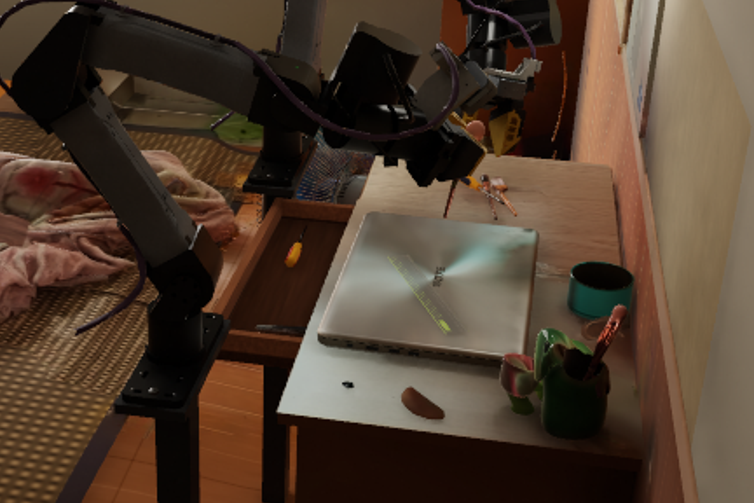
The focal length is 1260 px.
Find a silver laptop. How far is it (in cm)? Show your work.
Location: (484, 259)
Endpoints: (338, 279), (532, 301)
Span in the image = sqrt((532 - 338)^2 + (301 - 279)^2) = 195 px
Physical span: about 24.3 cm
Distance from the camera = focal length * physical span / span in the image = 1260 * 24.3 / 195 = 157.0 cm
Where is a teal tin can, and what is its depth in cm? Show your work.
Location: (611, 292)
Endpoints: (567, 290), (631, 290)
Span in the image = 631 - 567 = 64 px
Physical span: about 7.8 cm
Distance from the camera = focal length * physical span / span in the image = 1260 * 7.8 / 64 = 153.6 cm
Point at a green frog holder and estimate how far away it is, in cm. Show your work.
Location: (583, 400)
Endpoints: (508, 352), (605, 413)
Span in the image = sqrt((605 - 508)^2 + (413 - 352)^2) = 115 px
Physical span: about 12.2 cm
Distance from the camera = focal length * physical span / span in the image = 1260 * 12.2 / 115 = 133.7 cm
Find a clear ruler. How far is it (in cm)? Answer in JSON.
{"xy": [421, 282], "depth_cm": 160.0}
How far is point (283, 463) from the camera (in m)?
2.222
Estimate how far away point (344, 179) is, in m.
2.473
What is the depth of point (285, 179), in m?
1.912
